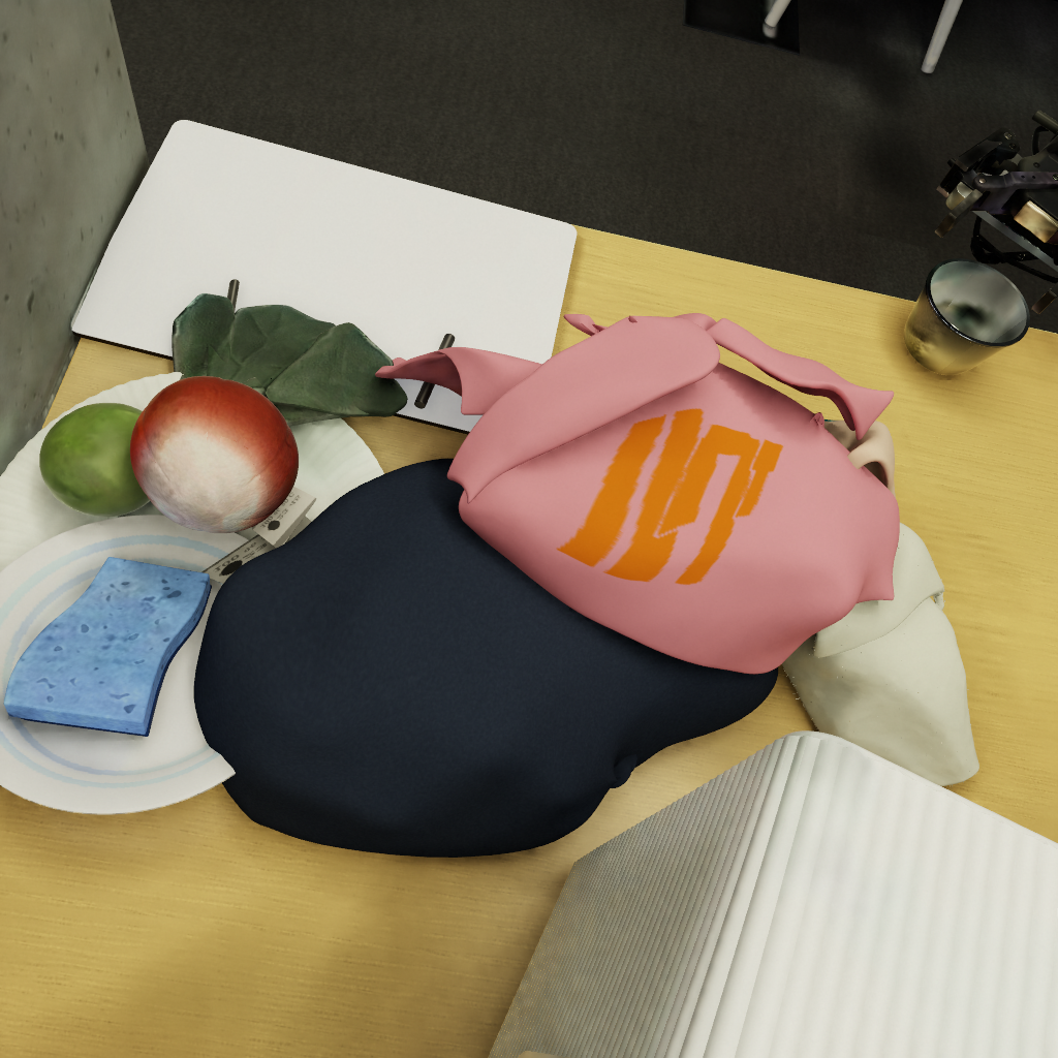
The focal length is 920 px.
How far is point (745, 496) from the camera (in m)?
0.453
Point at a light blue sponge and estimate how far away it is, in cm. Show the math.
Pixel: (139, 607)
Opposite edges: (70, 726), (143, 563)
Apparent span = √((143 - 70)² + (726 - 563)²) = 179 px
Actual span ≈ 9.4 cm
Depth = focal length · actual span / apparent span = 920 · 9.4 / 179 = 48.3 cm
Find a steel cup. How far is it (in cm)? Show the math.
Pixel: (973, 317)
Opposite edges: (943, 374), (993, 268)
Apparent span = √((993 - 943)² + (374 - 268)²) = 117 px
Actual span ≈ 8.5 cm
Depth = focal length · actual span / apparent span = 920 · 8.5 / 117 = 66.8 cm
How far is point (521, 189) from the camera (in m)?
1.721
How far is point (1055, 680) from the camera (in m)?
0.592
